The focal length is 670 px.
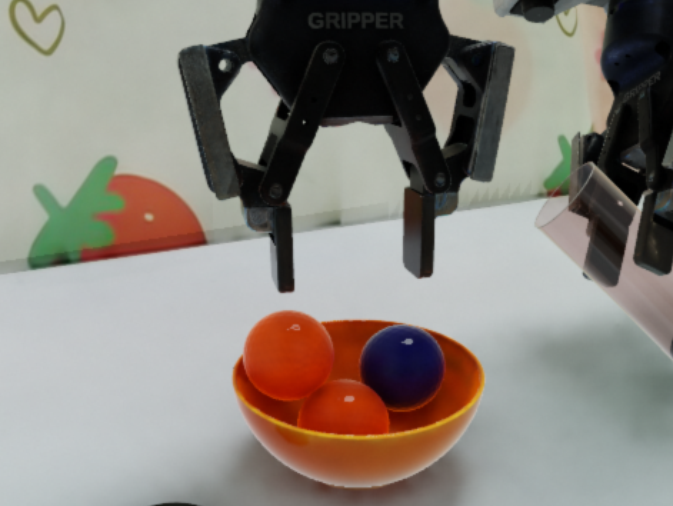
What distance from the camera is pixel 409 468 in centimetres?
26.7

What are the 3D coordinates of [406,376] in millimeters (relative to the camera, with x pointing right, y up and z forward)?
(32, -57, 305)

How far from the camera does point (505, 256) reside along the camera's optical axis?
629 mm

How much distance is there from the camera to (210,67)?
9.54 inches

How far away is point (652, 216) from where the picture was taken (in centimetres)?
31.4

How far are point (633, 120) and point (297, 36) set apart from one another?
216mm

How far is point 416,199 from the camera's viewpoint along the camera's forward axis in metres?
0.289

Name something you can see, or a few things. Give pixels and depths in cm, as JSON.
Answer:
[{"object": "orange ball", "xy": [297, 360], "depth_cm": 29.3}, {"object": "blue ball", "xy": [386, 365], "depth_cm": 30.8}]

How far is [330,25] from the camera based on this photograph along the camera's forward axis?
25.2 cm

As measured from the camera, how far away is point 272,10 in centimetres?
24.5

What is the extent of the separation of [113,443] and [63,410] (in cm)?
5.0

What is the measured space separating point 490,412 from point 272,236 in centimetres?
16.5

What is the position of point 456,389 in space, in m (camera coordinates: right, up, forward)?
(0.059, -0.066, 0.322)

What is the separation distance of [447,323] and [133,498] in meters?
0.267

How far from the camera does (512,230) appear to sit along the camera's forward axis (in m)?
0.713
